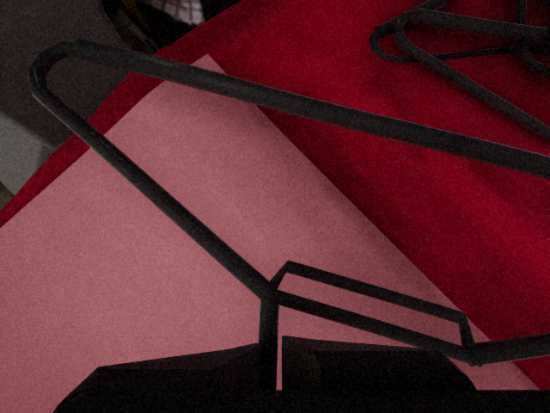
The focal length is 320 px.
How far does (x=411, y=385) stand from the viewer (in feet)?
0.133

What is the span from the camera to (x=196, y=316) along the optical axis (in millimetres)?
178

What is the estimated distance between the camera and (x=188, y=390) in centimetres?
4.0

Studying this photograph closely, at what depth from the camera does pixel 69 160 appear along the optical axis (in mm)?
208

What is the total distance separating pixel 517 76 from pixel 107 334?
332mm

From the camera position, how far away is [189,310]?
17.9cm

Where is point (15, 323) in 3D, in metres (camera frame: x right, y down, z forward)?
(-0.148, 0.067, 0.184)

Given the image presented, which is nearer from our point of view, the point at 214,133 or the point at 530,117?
the point at 214,133

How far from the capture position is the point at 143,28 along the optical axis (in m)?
0.547

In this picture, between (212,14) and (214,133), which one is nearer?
(214,133)

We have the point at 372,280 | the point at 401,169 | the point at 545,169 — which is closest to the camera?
the point at 545,169

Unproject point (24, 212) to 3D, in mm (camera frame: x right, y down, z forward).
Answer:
(-149, 3, 191)

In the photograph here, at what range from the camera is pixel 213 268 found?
0.589 feet

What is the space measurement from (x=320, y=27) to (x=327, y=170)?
117 millimetres

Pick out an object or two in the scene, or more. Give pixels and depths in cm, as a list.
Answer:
- black hanger (358, 121): 14.4 cm

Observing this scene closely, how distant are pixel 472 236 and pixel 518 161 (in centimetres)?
8.2

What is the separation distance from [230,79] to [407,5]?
0.200 metres

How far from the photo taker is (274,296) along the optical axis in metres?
0.115
